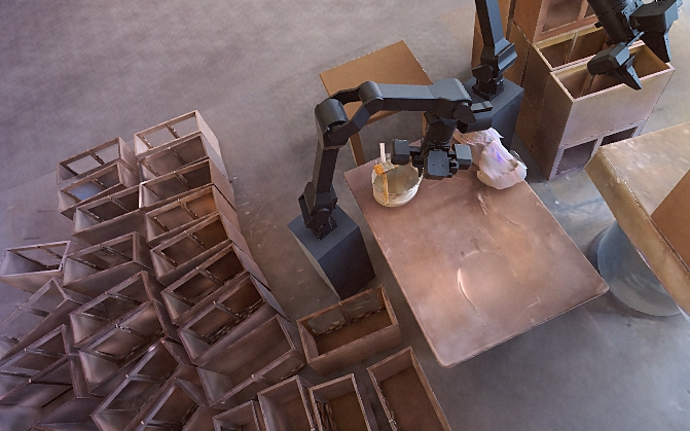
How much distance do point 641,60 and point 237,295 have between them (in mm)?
1387

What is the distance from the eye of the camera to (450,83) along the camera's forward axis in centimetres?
84.8

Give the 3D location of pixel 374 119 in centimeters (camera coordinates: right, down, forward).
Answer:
(10.0, -32.4, 144.7)

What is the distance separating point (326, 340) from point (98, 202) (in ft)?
3.257

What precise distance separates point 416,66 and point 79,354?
1437 mm

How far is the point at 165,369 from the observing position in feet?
4.536

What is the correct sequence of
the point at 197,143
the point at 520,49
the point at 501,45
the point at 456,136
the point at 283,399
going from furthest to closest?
the point at 197,143 > the point at 520,49 > the point at 283,399 > the point at 456,136 > the point at 501,45

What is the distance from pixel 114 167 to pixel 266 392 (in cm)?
108.3

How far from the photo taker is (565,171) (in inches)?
57.81

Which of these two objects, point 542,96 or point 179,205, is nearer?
point 542,96

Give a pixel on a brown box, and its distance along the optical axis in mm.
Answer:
[11,428], 1274 mm

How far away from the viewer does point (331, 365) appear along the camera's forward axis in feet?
4.109

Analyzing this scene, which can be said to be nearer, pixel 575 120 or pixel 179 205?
pixel 575 120

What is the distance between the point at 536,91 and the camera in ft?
4.411

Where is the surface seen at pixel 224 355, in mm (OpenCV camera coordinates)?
(-346, 401, 1230)

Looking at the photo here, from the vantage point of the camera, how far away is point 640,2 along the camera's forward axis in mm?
780

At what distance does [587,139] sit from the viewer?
52.25 inches

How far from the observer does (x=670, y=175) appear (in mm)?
943
